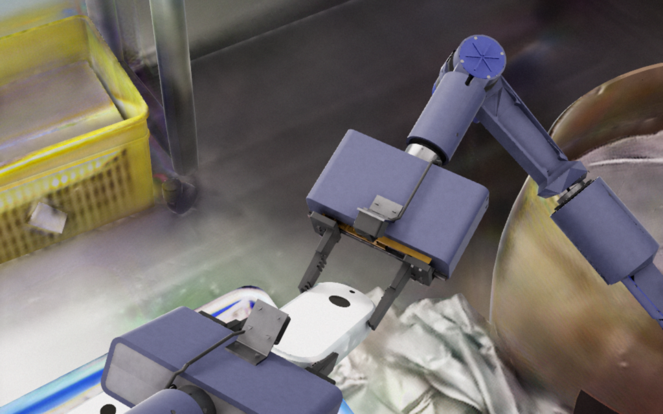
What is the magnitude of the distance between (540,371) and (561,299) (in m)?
0.217

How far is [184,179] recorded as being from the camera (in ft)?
7.509

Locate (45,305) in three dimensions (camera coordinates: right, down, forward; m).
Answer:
(-0.630, 0.216, 2.032)

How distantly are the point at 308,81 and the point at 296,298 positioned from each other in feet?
5.820

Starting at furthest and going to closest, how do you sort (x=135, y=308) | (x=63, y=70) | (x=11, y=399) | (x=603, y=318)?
(x=63, y=70) → (x=135, y=308) → (x=11, y=399) → (x=603, y=318)

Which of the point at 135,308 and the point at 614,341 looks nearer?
the point at 614,341

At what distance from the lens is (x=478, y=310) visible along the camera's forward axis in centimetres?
205.6

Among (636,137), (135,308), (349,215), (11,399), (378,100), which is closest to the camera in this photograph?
(349,215)

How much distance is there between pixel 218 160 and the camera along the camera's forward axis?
233.6 cm

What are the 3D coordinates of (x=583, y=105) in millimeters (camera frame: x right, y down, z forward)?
(439, -178, 1604)

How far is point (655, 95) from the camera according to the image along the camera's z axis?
1711 mm

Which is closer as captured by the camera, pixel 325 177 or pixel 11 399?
pixel 325 177

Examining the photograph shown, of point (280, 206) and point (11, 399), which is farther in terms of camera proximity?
point (280, 206)

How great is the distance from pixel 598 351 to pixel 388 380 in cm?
38.9

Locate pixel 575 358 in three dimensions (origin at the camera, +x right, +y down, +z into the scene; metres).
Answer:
(0.414, 0.257, 1.564)

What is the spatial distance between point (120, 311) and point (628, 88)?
1.154 metres

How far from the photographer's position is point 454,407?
1.686 metres

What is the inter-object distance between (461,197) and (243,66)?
181.4 centimetres

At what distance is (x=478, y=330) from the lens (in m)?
1.749

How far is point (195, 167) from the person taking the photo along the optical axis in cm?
218.7

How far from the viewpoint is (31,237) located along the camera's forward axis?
207.7cm

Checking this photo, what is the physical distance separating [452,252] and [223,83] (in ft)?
5.886

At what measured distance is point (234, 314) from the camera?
1328 mm
